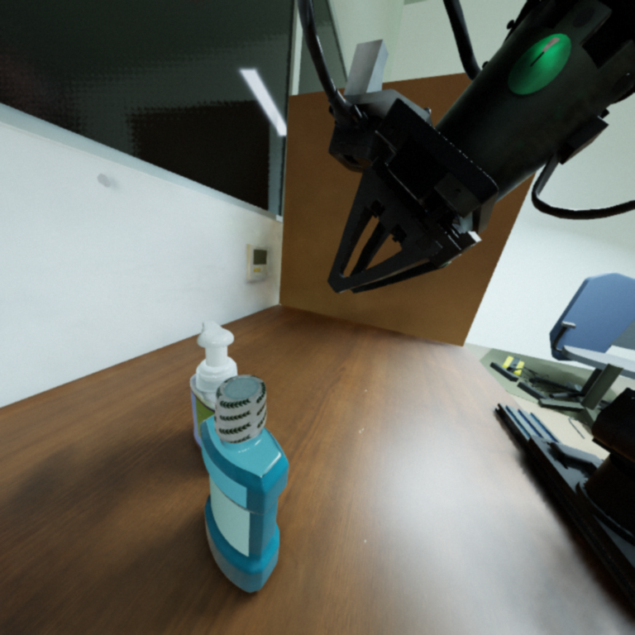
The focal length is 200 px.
What's the distance to the teal mouthwash bottle at [253, 472] from the camera position? Measure in m. Number only.
0.120

What depth does the camera see the spot at pixel [274, 384] at? Measure in m. Number only.
0.396

distance the teal mouthwash bottle at [253, 472] and the spot at pixel [183, 74]
Measure in m. Number only.
0.733

I need to know which of the spot at pixel [183, 74] and the spot at pixel [599, 485] is farther from the camera.
spot at pixel [183, 74]

From the camera, how far is the spot at pixel [236, 307]? Measure in m. Number only.
0.683

